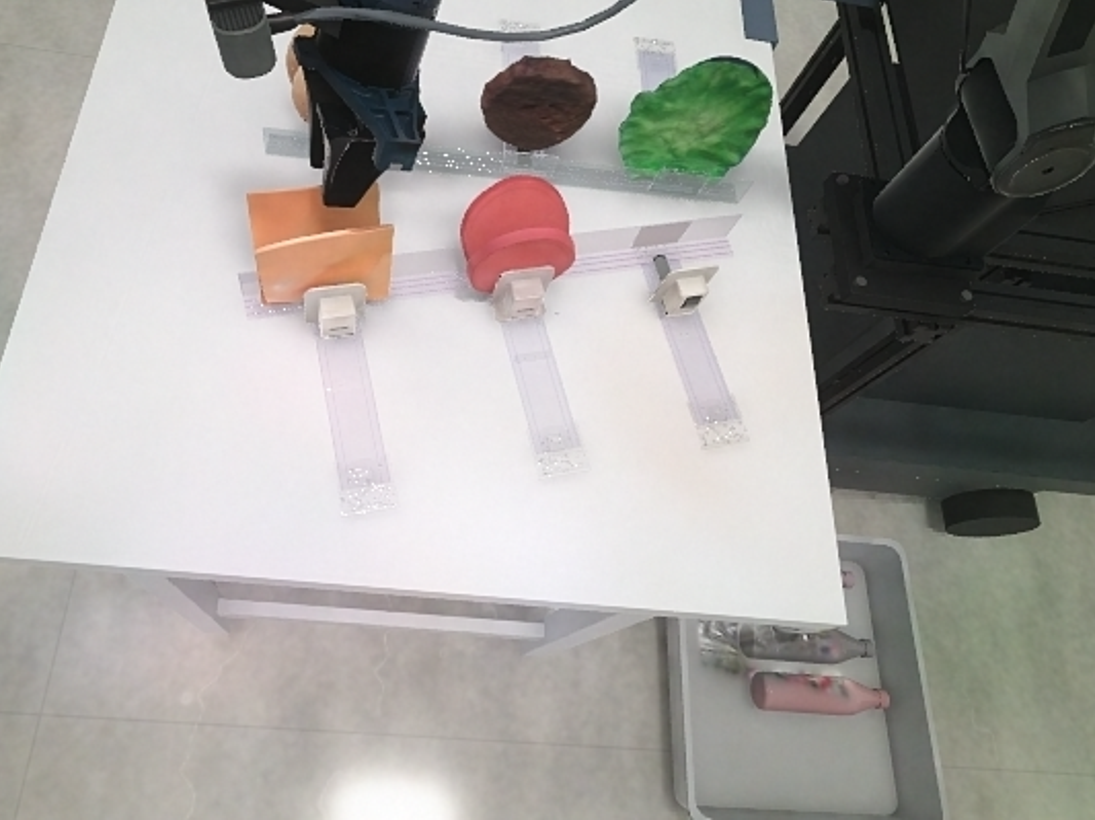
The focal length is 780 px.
**Question:** Determine whether the dark brown meat patty at column 516, row 105 is wider than 22cm. (yes/no)
**Answer:** No

**Question:** What's the range from the camera to the green lettuce at column 699, row 124?
**Answer:** The depth is 63.0cm.

